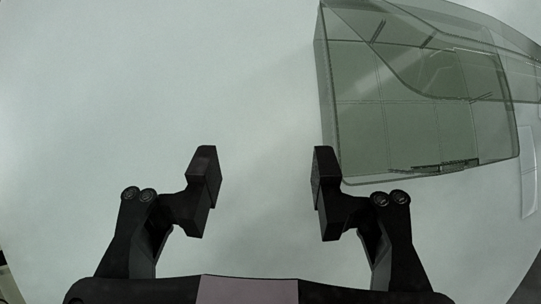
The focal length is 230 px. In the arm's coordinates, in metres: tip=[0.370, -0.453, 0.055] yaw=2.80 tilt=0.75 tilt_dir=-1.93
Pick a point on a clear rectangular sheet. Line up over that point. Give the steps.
Clear rectangular sheet: at (526, 153)
Going straight down, the gripper lands at: (269, 170)
Offset right in the image ≈ 0.292 m
Offset up in the image ≈ 0.002 m
Image right, in the arm's axes = (cos(yaw), sin(yaw)) = (cos(2.80), sin(2.80)) = (-0.942, 0.335)
Image up, in the arm's axes = (-sin(yaw), cos(yaw)) = (-0.335, -0.942)
Move = offset right × image right + offset up × image up = 0.292 × (-0.942, 0.335) + 0.002 × (-0.335, -0.942) = (-0.276, 0.096) m
Goal = tip + move = (0.370, -0.453) + (-0.276, 0.096) = (0.094, -0.357) m
Distance to move = √((-0.276)² + 0.096²) = 0.292 m
Already lined up (within 0.02 m)? 0.292 ≥ 0.02, so no
